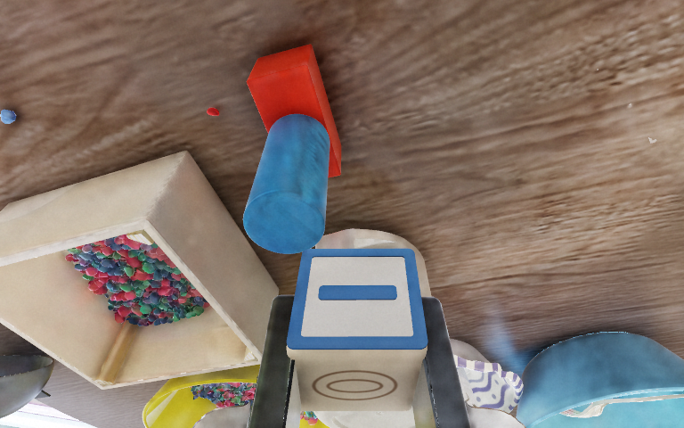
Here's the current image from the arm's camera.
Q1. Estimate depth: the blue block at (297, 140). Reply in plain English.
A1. Along the camera's viewing axis, the blue block at (297, 140) is 15.8 centimeters out.

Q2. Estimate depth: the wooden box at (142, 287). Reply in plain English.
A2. Along the camera's viewing axis, the wooden box at (142, 287) is 28.4 centimeters out.

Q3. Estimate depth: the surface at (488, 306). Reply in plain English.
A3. Along the camera's viewing axis, the surface at (488, 306) is 31.7 centimeters out.

